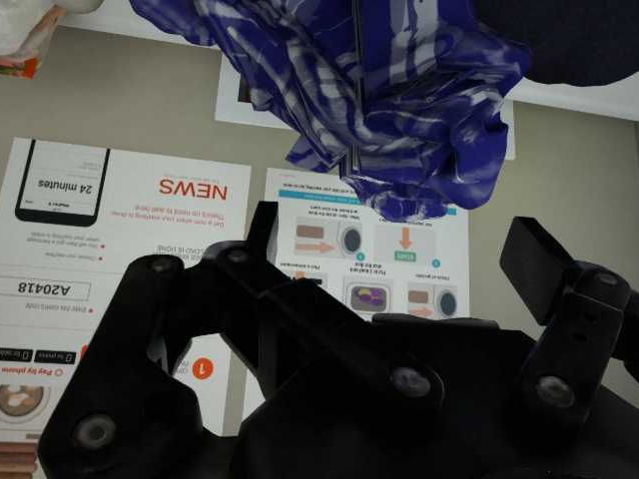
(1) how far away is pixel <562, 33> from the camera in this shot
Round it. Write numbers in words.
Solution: thirty-seven centimetres
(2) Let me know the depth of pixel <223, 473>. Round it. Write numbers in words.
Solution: seven centimetres
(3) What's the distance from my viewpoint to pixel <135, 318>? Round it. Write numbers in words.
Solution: nine centimetres
